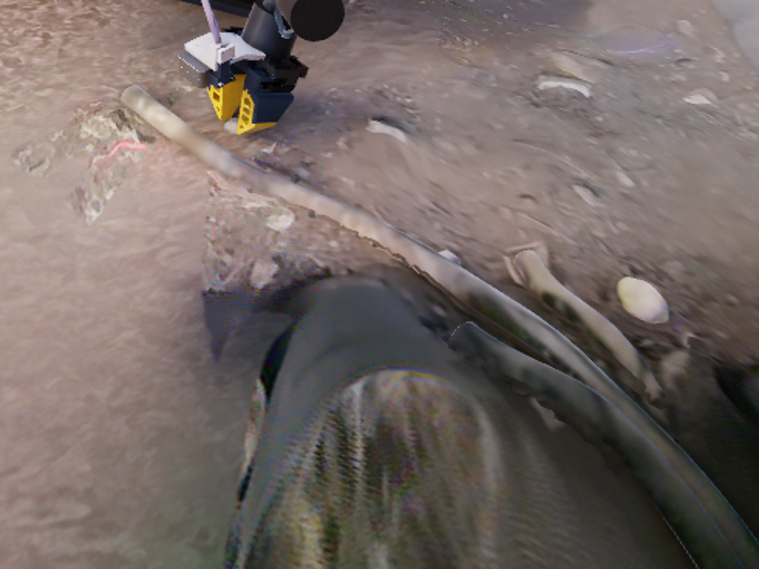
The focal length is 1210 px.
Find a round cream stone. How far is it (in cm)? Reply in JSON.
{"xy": [650, 310], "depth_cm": 114.5}
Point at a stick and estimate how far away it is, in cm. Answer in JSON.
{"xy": [614, 336], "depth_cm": 109.5}
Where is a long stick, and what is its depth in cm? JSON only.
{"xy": [509, 362], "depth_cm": 106.1}
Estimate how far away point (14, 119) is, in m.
1.353
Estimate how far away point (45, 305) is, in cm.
118.3
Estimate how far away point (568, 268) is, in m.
1.190
